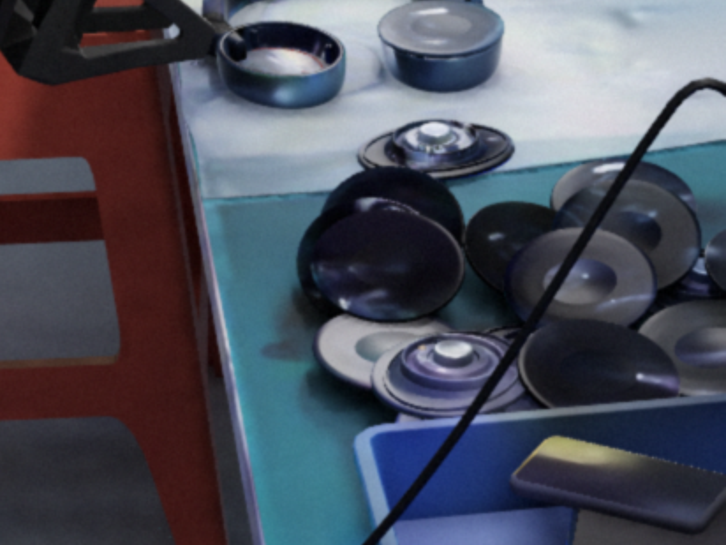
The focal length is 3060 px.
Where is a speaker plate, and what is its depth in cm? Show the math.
Pixel: (416, 284)
Endpoints: (312, 267), (464, 267)
Size in the image = 464 − 312 = 152 px
Real size ≈ 7.0 cm
Depth = focal length × real size ÷ size in the image = 3060 × 7.0 ÷ 152 = 140.9 cm
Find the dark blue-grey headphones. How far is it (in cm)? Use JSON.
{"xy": [437, 30], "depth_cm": 165.7}
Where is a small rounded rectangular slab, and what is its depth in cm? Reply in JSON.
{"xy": [591, 482], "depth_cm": 118.7}
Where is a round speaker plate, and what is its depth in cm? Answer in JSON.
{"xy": [450, 141], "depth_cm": 155.4}
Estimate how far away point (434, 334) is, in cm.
134.4
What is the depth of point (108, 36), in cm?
235.3
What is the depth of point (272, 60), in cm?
166.6
